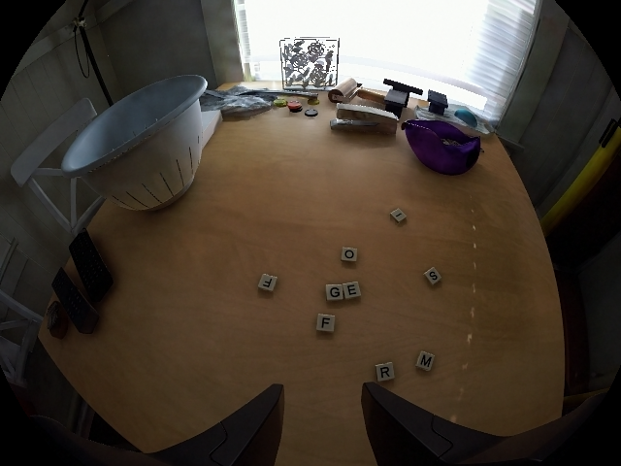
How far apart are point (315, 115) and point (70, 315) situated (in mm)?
605

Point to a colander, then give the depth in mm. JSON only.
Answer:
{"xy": [135, 161], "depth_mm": 210}

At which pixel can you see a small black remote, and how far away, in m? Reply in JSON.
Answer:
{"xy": [81, 321], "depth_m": 0.194}

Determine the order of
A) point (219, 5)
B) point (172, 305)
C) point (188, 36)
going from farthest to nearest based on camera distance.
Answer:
point (188, 36) → point (219, 5) → point (172, 305)

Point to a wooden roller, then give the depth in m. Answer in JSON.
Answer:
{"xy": [342, 93], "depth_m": 0.490}

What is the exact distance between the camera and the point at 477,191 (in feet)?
1.140

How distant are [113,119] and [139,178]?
0.716 ft

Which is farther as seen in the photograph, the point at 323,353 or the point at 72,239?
the point at 72,239

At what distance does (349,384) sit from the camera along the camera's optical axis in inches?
7.82

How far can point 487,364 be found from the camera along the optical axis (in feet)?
0.628

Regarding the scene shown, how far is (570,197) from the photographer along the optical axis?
0.385 meters

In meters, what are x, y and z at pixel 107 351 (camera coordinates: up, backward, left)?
(-0.162, -0.200, 0.277)

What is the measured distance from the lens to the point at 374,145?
413 mm

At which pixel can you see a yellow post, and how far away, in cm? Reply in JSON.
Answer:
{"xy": [570, 204], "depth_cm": 39.0}

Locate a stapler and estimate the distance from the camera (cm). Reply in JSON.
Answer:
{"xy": [356, 117], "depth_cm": 41.4}

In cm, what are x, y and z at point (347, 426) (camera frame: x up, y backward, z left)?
(-19.3, -17.3, -3.7)

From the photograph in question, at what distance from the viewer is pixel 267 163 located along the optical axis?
1.262ft

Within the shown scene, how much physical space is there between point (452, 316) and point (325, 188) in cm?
25.1

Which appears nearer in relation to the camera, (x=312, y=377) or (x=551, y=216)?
(x=312, y=377)

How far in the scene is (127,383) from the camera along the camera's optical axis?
0.181 meters

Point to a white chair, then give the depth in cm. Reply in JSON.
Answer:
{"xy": [79, 112], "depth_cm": 44.5}

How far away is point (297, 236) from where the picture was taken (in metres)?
0.300

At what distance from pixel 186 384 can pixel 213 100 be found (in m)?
0.630
